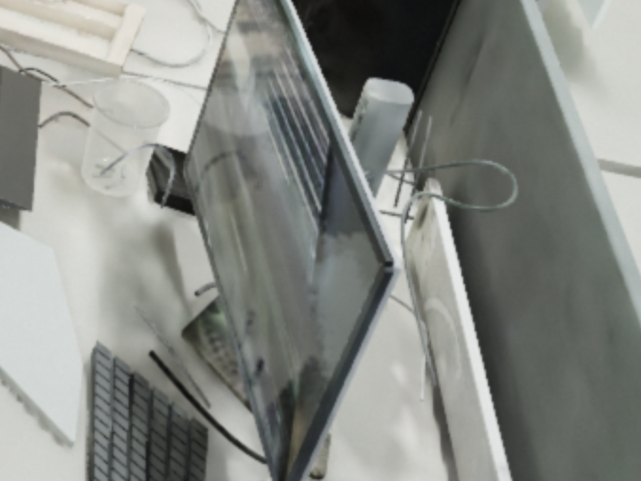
Of the pair the off-white tray located at column 104, row 46 and the keyboard located at column 150, row 468, the one farther out is the off-white tray.
The depth at the point at column 485, row 23 is 2.18 m.
In this photo, of the point at column 589, row 328 and the point at column 590, row 82, the more distant one is the point at column 590, row 82.
Measured from the camera, the monitor located at column 273, row 332 is 1.67 m away.
The direct distance between the monitor located at column 273, row 332 and the off-white tray located at column 104, row 46 works out to 0.87 m.
As the crow flies, the keyboard located at column 150, row 468 to the point at column 34, row 46 is 0.86 m.
Measured from the camera, the white flat slab located at column 29, row 356 is 1.79 m away.
